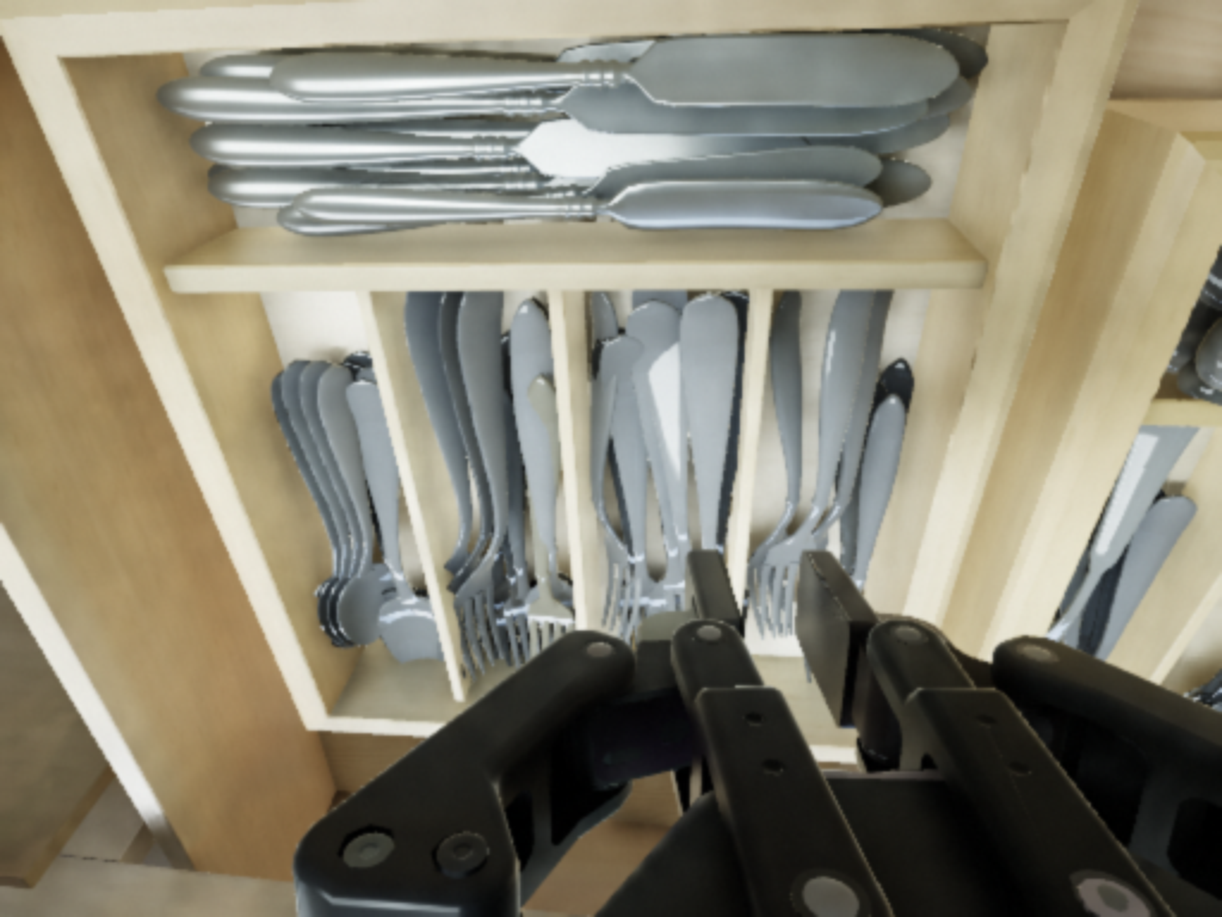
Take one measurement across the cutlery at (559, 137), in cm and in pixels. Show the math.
True size ~ 24.5 cm
Endpoints: (193, 149), (946, 126)
Size in the image = sqrt((946 - 193)**2 + (149 - 126)**2) = 753 px
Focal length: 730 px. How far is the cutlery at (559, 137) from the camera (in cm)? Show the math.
Depth = focal length * true size / size in the image = 730 * 24.5 / 753 = 23.8 cm
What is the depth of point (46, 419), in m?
0.252
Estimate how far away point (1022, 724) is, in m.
0.091
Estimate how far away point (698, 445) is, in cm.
29.5
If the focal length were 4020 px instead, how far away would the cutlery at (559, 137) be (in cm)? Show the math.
Depth = focal length * true size / size in the image = 4020 * 24.5 / 753 = 130.8 cm
